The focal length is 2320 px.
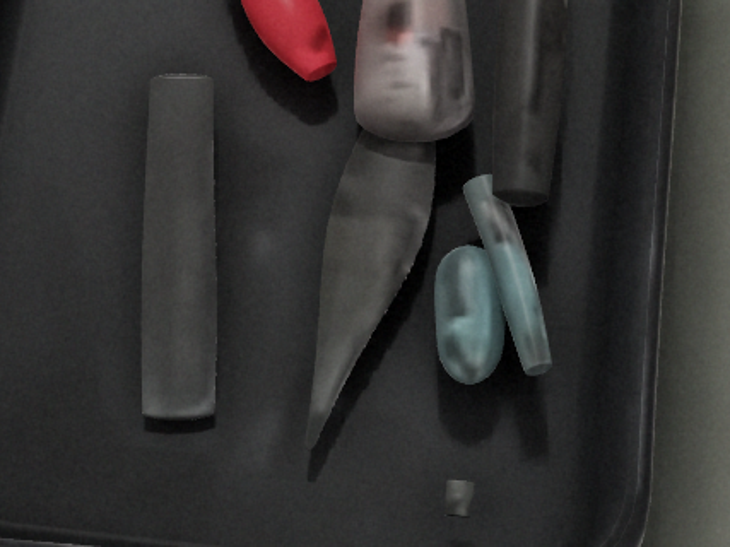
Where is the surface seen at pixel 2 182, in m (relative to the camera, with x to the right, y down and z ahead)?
(-0.078, -0.020, 0.498)

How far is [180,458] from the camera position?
0.48 m

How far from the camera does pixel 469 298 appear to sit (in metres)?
0.47

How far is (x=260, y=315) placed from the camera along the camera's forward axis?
48.6 cm

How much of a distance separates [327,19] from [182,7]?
0.106 ft

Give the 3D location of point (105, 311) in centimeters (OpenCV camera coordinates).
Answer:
(-5.5, 0.8, 48.8)

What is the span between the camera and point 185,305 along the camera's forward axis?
480 mm

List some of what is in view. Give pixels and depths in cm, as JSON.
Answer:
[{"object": "pale pinkish rounded block", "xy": [417, 55], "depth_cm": 47.8}, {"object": "grey pointed blade", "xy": [363, 279], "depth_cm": 47.7}, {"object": "grey flat bar", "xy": [178, 130], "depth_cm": 48.7}, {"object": "teal oval block", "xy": [476, 306], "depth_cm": 46.8}, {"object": "dark grey rod", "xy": [518, 103], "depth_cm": 47.4}, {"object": "translucent teal tube", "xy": [506, 241], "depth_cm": 46.9}]

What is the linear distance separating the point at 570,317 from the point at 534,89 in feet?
0.16

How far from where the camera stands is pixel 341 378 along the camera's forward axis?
473 millimetres

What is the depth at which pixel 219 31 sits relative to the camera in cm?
50.7

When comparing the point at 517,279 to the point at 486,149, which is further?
the point at 486,149

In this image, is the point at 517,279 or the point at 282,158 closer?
the point at 517,279

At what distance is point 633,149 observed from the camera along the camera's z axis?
1.576 ft

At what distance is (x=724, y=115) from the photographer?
50.3cm

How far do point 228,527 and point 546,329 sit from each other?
7.8 centimetres

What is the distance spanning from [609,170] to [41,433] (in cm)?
13.1
